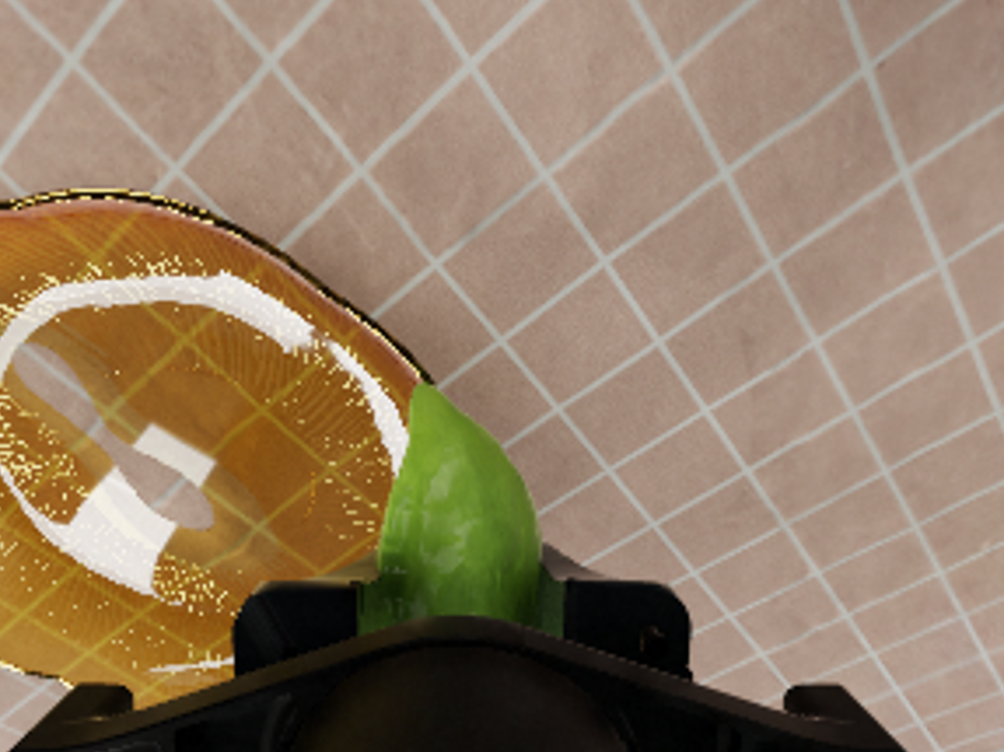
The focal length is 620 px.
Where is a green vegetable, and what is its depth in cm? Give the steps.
Pixel: (432, 529)
Endpoints: (388, 503), (534, 506)
Size in pixels = √((534 − 388)² + (506 − 503)²) = 146 px
True size ≈ 3.5 cm
Distance from the camera = focal length × true size ÷ size in pixels = 620 × 3.5 ÷ 146 = 14.9 cm
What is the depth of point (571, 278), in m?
0.230
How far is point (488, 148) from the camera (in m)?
0.204
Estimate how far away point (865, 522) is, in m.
0.292
